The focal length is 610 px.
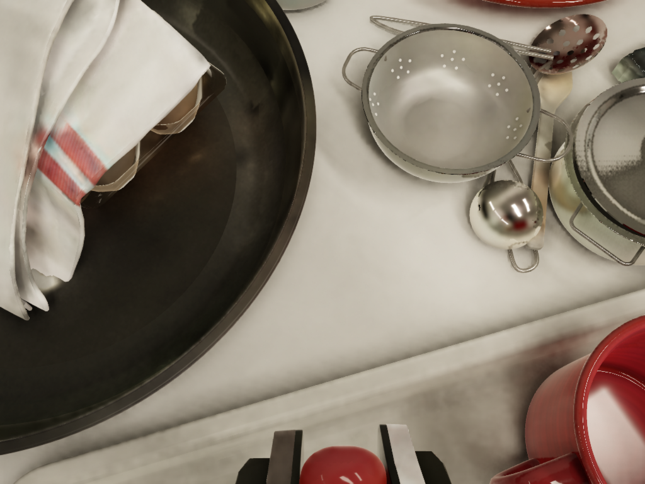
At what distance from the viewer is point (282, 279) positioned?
0.33 metres

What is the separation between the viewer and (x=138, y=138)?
0.27 metres

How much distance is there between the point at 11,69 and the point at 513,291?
0.883 ft

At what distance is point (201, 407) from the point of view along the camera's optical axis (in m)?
0.31

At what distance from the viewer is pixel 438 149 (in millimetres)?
354

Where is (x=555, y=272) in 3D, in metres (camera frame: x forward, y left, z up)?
(0.336, -0.128, -0.017)

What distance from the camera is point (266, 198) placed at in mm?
339

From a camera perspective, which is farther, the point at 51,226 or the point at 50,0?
the point at 51,226

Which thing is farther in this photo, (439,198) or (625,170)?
(439,198)

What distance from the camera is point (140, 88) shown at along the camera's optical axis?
10.92 inches

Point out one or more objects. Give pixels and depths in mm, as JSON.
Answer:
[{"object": "small steel ladle", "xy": [496, 216], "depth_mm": 326}, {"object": "small steel slotted spoon", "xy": [540, 45], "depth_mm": 387}, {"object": "small steel colander", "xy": [431, 122], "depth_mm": 360}]

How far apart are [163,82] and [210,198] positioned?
8.4 cm

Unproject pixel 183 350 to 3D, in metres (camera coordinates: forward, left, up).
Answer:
(0.299, 0.068, -0.053)

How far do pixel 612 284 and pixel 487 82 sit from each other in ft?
0.44

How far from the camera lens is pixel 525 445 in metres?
0.30

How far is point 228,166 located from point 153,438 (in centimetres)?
15.5

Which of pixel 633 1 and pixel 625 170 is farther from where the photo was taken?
pixel 633 1

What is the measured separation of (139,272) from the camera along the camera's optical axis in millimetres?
328
